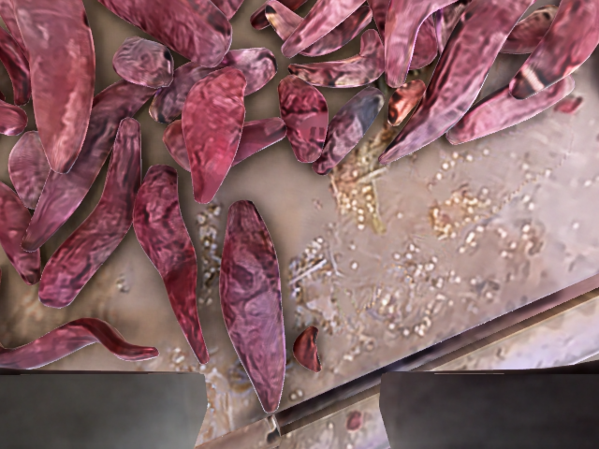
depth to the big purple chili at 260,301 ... 185 mm
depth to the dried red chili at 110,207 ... 193 mm
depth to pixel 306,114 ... 194 mm
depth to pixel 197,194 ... 169 mm
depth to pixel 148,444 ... 56 mm
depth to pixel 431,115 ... 195 mm
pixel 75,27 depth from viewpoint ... 187 mm
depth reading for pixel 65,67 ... 180 mm
